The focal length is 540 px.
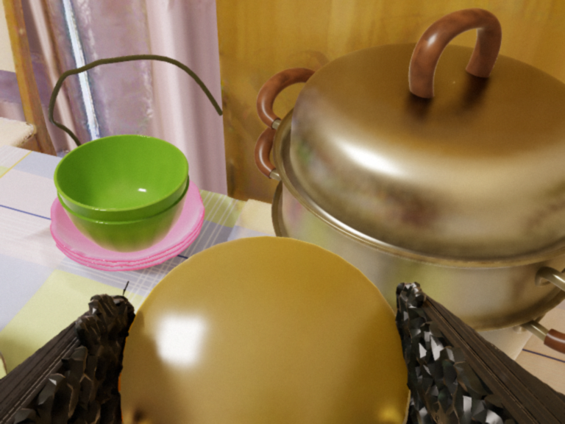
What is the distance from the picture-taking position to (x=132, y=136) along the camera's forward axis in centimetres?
67.9

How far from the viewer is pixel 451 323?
7.9cm

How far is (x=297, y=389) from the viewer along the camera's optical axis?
8.7 centimetres

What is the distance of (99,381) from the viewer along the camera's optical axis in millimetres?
80

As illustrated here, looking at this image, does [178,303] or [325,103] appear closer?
[178,303]

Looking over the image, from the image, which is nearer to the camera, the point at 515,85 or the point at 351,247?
the point at 351,247

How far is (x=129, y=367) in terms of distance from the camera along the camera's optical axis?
0.089m

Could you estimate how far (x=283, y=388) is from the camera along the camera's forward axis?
0.087m

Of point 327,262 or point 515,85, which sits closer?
point 327,262

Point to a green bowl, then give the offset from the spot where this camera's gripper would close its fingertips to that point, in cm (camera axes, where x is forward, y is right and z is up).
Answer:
[151,228], offset (50.5, -14.3, 0.1)

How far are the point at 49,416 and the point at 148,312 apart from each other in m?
0.032

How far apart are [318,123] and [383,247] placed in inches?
4.18

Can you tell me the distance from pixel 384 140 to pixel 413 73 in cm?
6.4

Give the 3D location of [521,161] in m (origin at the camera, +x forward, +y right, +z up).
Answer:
(0.359, 0.159, 0.033)

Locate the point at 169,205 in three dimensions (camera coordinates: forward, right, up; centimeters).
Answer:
(60.6, -12.6, 0.7)

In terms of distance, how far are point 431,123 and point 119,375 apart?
0.334 m

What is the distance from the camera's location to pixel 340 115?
0.401 metres

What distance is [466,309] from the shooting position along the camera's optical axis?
0.404 m
